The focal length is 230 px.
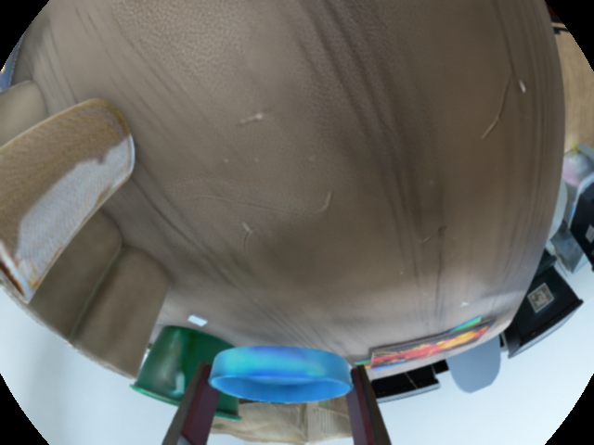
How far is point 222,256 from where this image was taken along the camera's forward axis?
0.513 feet

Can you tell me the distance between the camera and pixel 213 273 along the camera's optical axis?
170mm

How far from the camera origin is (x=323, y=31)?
7.0 cm

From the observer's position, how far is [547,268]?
0.806m

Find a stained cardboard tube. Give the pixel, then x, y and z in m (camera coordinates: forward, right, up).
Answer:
(45,158), at (0.047, -0.098, 0.025)

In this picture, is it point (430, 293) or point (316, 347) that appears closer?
point (430, 293)

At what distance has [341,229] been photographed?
136mm

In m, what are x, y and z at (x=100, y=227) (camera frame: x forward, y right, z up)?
(0.127, -0.146, -0.004)

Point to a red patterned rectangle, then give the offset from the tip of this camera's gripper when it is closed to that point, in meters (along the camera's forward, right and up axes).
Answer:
[412, 354], offset (0.179, 0.182, -0.118)

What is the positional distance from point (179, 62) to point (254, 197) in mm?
82

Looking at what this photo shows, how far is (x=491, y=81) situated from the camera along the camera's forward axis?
7.0 centimetres

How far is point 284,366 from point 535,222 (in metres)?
0.229

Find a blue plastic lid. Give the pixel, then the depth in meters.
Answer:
(247, 381), 0.109 meters

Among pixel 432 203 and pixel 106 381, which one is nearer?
pixel 432 203

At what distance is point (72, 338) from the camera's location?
0.287ft

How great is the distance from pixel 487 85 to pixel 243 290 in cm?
21.9

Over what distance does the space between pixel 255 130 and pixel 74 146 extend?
86 millimetres

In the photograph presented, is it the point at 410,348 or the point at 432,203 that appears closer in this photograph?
the point at 432,203

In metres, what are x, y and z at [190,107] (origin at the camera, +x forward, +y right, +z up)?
(0.091, -0.050, 0.055)

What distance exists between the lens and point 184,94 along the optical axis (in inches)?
3.43
